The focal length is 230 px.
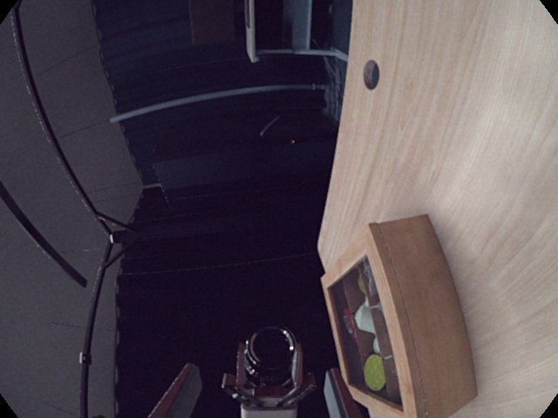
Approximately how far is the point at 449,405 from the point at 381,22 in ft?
1.524

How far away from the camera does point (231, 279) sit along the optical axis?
1.712 m

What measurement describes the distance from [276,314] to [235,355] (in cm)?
43.7

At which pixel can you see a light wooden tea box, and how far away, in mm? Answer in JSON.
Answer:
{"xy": [371, 322], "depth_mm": 237}

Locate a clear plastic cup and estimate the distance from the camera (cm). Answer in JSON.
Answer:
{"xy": [270, 353], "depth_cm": 19.5}

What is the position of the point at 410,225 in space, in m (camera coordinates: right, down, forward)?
(0.143, 0.018, 0.222)

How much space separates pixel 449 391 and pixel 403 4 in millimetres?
428

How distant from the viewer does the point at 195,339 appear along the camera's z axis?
1462 mm

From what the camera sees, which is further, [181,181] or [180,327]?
[181,181]

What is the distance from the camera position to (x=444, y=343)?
156 mm

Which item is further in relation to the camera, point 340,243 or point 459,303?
point 340,243

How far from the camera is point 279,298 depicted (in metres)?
1.686

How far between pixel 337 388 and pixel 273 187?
6.332 feet

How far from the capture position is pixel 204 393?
1.153m

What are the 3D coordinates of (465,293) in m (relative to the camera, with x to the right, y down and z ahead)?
(0.192, 0.087, 0.172)

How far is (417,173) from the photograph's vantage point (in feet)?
0.795

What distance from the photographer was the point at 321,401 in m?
1.157

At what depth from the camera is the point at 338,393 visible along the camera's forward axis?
92 mm

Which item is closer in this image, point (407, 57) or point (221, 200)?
point (407, 57)
